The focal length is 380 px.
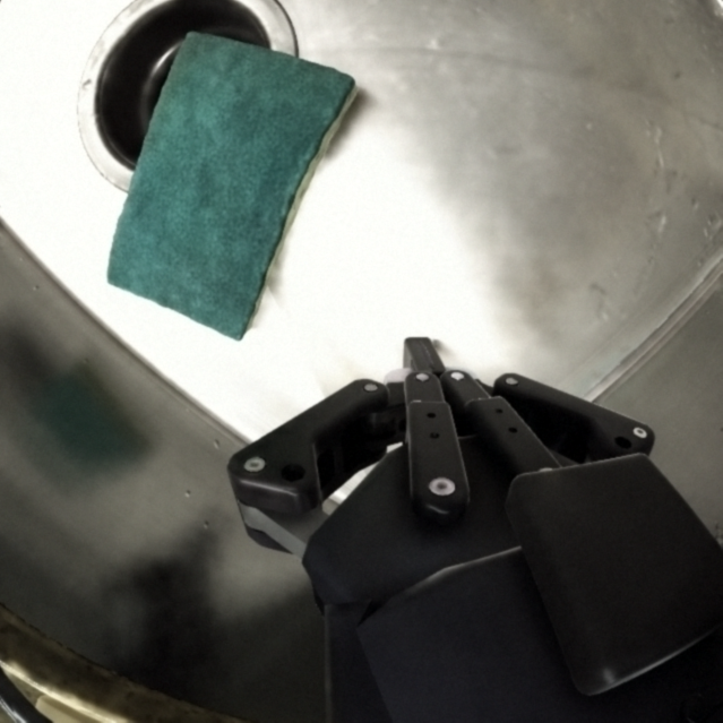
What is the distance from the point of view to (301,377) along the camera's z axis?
0.180 meters

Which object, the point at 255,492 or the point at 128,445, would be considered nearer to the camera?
the point at 255,492

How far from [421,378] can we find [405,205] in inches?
2.87

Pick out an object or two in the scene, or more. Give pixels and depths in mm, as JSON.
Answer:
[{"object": "green sponge", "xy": [249, 164], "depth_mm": 120}]

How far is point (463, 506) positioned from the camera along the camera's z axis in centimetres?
6.9

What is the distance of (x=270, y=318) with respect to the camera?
0.168 metres

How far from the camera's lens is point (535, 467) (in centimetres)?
7.6

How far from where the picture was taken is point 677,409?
133 millimetres

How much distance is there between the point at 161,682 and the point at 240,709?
0.102 feet

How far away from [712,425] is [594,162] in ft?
0.422

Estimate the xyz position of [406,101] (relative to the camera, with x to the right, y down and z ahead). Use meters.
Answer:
(0.018, -0.104, 0.125)

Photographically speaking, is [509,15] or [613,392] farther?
[613,392]

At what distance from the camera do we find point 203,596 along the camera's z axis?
0.115 m

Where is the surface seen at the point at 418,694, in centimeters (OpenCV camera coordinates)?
(0.6, 3.8, 3.0)

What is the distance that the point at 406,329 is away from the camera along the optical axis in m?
0.169

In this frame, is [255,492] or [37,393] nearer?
[255,492]

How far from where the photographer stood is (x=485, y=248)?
0.151 m

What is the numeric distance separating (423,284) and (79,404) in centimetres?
15.7
